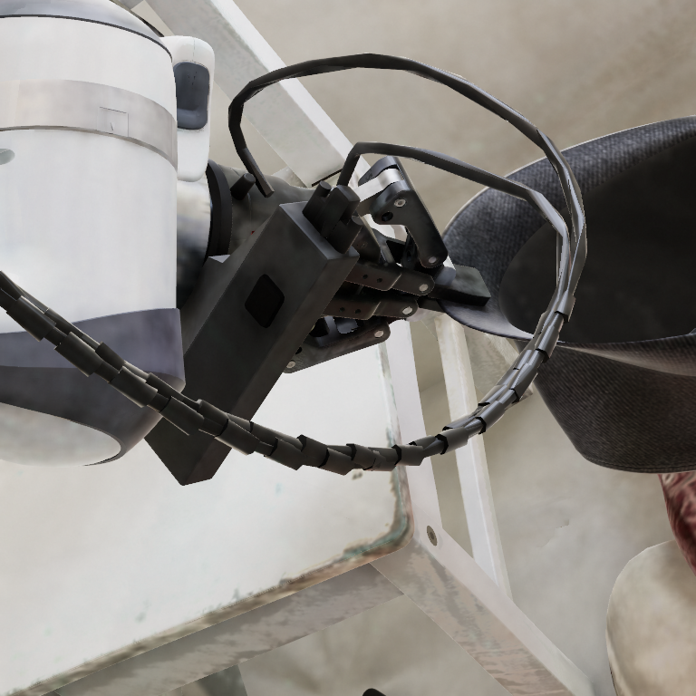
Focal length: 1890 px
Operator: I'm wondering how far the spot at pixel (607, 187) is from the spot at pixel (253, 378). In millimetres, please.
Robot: 300
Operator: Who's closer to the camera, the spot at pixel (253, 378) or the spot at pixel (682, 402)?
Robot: spot at pixel (253, 378)
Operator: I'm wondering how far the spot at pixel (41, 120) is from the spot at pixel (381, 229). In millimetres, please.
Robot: 454
